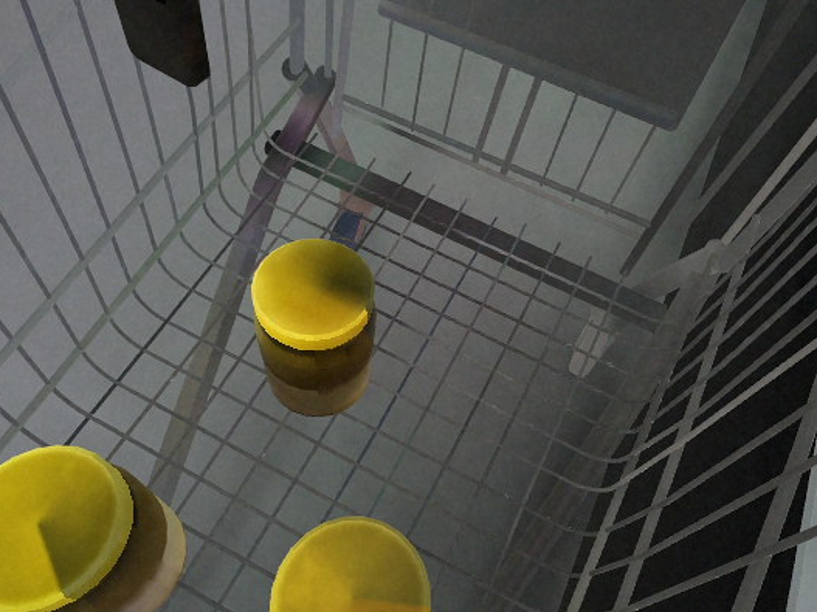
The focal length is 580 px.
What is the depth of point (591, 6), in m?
0.364
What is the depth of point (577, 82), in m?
0.383
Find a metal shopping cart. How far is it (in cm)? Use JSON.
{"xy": [620, 44], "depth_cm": 37.0}
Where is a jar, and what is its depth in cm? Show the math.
Location: (303, 287)
Edge pixels: (254, 331), (375, 324)
Size in pixels = sqrt((375 - 254)^2 + (331 - 324)^2) = 121 px
Real size: about 6.6 cm
Distance from the camera = focal length * real size / size in pixels = 580 * 6.6 / 121 = 31.6 cm
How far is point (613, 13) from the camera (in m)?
0.360
